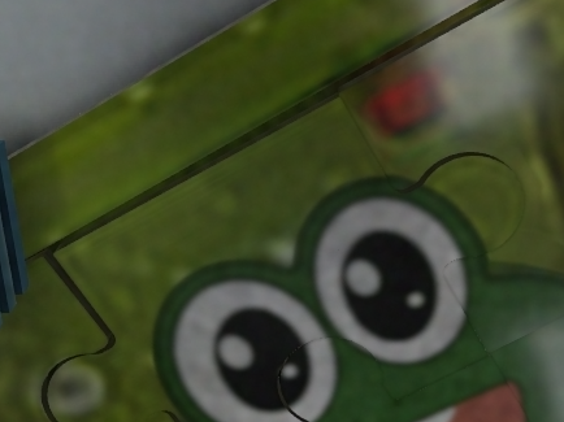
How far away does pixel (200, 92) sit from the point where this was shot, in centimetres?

The camera is 10.3 centimetres from pixel (200, 92).

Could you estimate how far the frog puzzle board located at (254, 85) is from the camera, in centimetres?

It's 10.2 centimetres away.

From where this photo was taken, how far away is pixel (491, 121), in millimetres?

It's 102 millimetres away.

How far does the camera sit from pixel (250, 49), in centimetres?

Its depth is about 10.0 centimetres.

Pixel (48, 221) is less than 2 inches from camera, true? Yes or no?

No

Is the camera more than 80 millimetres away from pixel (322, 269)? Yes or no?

Yes

